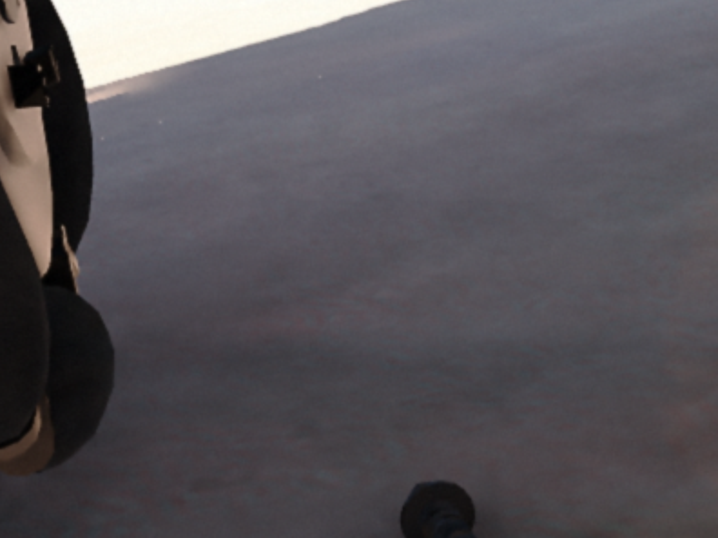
nearer to lens (the small dark fastener seen at x=423, y=528 / the spot at pixel x=526, y=198):
small dark fastener seen at x=423, y=528
the spot at pixel x=399, y=276 observed depth (mm):
375
depth at the spot at pixel x=124, y=515 (mm):
276
